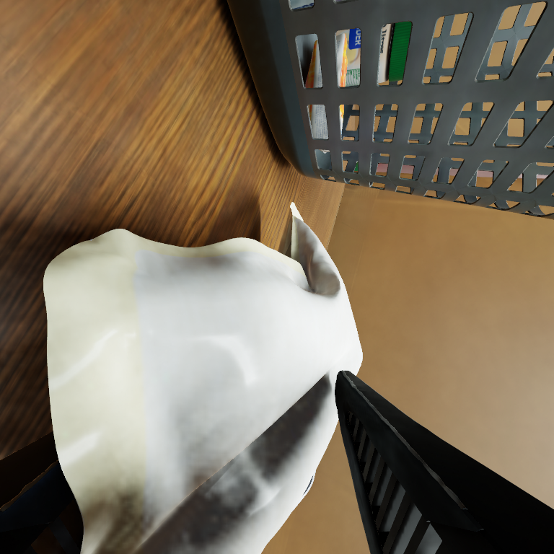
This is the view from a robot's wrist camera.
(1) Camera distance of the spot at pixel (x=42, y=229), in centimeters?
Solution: ~8.4cm
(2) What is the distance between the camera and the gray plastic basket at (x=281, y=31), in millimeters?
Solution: ~126mm
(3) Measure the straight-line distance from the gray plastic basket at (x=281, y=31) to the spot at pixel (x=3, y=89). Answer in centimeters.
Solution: ~12.8cm
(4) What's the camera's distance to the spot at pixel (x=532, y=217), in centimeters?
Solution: ~44.6cm
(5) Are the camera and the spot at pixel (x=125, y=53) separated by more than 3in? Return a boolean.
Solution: True
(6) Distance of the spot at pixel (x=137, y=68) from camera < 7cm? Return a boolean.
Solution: False
